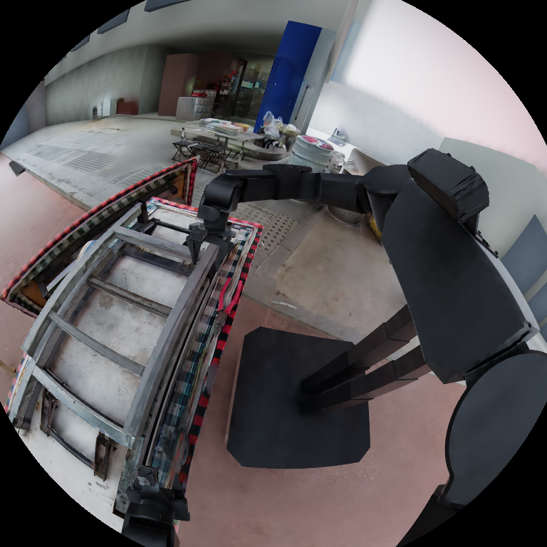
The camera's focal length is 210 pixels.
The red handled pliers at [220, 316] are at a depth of 21.1 inches.
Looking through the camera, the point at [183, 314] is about 16.4 inches away.
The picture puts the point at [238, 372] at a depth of 29.3 inches.
